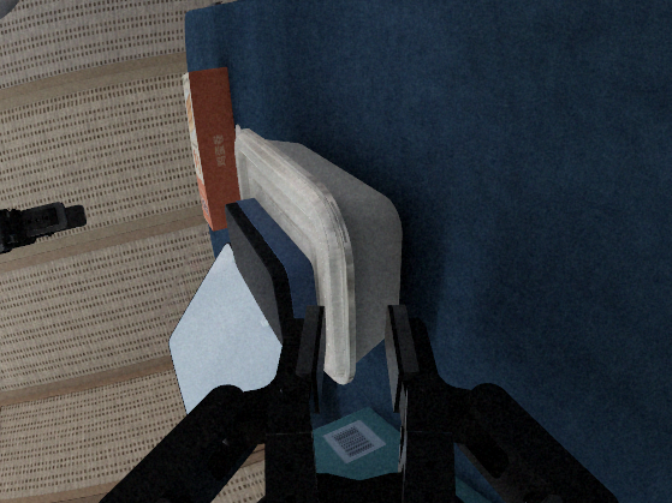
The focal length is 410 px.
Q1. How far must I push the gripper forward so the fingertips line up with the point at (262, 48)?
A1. Around 10.7 inches to go.

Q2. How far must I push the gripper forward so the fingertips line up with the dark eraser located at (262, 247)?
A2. Around 3.1 inches to go.

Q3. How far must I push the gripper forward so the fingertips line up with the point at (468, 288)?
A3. Around 1.2 inches to go.

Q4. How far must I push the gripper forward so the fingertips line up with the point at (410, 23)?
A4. Around 2.9 inches to go.

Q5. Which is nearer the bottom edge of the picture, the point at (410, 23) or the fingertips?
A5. The fingertips are nearer the bottom of the picture than the point at (410, 23).

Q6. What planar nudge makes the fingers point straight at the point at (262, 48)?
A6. 3.3 inches left and 3.6 inches up to line up with the point at (262, 48).

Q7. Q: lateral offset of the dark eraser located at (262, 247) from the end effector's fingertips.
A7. 2.0 inches left.

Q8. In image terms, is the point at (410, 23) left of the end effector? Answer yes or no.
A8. no

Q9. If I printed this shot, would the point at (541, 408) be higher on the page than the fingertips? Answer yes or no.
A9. No.

